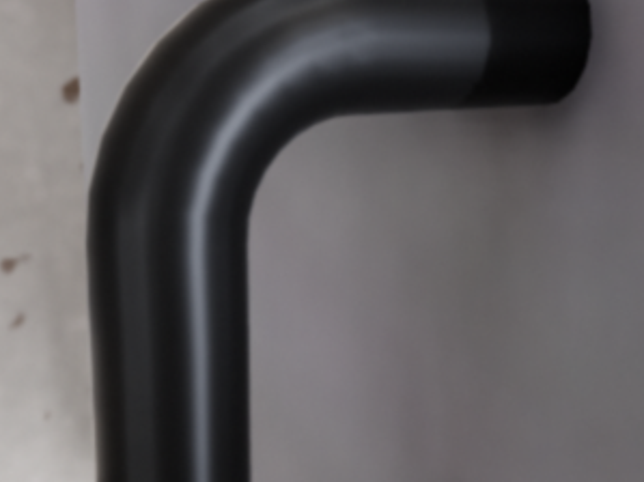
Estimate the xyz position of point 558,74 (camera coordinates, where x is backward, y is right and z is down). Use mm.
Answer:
(-75, 14, -10)

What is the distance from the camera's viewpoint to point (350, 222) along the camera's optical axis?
0.103m

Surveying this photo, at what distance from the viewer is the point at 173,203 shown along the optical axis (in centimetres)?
6.4

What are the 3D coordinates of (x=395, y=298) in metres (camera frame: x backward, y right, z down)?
(-0.098, 0.006, 0.005)

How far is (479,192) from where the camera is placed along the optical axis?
8.6 centimetres

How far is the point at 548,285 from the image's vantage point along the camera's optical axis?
0.080 meters

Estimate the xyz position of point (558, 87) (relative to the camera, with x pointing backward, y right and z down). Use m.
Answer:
(-0.076, 0.014, -0.009)

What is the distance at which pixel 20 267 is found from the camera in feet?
2.447

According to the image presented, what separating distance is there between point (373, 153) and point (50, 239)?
2.212 feet

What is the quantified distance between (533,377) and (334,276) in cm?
2.8

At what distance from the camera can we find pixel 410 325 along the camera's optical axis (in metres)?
0.096

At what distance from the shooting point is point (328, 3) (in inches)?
2.63

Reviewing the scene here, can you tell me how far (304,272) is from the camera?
0.112 metres

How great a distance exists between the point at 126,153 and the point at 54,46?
69.1cm

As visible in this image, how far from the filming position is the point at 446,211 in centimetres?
9.0
